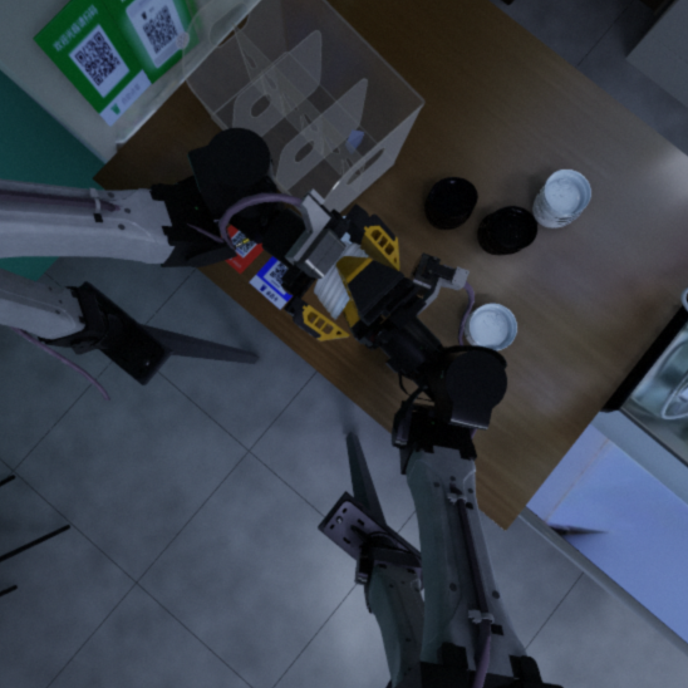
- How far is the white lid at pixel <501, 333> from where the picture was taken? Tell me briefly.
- About 61.3 centimetres from the camera.
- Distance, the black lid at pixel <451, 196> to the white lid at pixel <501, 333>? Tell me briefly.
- Somewhere around 26.4 centimetres.
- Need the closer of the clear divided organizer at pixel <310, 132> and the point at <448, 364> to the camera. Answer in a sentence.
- Pretty sure it's the point at <448, 364>.
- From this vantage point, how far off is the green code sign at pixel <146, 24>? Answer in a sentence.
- I'd estimate 53.7 centimetres.
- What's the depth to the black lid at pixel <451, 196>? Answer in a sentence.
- It's about 62.9 centimetres away.
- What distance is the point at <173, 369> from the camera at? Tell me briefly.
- About 167.7 centimetres.
